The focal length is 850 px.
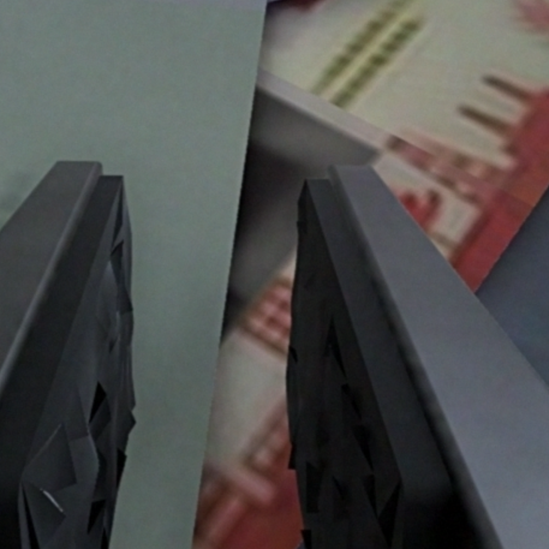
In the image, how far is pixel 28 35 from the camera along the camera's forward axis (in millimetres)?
132

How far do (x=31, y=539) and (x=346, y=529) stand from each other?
18 mm

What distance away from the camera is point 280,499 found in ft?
0.324

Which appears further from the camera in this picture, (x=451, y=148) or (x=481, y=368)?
(x=451, y=148)

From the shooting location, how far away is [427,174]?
13.0cm

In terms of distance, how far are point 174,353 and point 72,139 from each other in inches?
1.49

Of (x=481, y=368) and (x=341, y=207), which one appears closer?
(x=481, y=368)

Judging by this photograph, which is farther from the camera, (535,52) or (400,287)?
(535,52)

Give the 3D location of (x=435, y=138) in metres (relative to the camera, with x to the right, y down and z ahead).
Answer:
(0.025, -0.021, 0.134)

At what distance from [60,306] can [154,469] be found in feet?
0.173

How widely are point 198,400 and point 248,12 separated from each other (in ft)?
0.224

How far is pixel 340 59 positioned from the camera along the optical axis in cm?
14.3

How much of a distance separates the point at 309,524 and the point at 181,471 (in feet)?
0.121

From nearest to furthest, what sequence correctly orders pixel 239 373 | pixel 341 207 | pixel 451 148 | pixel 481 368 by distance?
1. pixel 481 368
2. pixel 341 207
3. pixel 239 373
4. pixel 451 148

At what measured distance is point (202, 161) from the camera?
0.121m

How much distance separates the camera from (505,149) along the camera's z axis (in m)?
0.133

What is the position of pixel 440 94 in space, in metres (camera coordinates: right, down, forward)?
(0.026, -0.029, 0.139)

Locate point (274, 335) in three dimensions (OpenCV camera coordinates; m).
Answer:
(0.000, 0.008, 0.112)

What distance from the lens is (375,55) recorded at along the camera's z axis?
0.471 feet

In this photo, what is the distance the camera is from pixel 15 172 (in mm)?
118

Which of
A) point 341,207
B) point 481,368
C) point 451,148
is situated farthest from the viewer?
point 451,148

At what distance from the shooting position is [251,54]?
133 millimetres

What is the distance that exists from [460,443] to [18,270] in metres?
0.028
